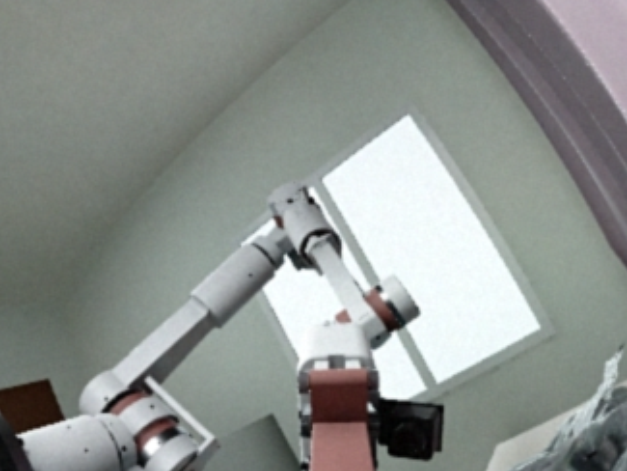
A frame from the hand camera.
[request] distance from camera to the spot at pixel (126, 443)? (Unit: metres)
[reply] 0.489 meters
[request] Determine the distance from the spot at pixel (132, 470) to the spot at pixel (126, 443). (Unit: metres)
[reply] 0.034 meters
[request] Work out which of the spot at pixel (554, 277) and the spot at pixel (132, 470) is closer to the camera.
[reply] the spot at pixel (132, 470)
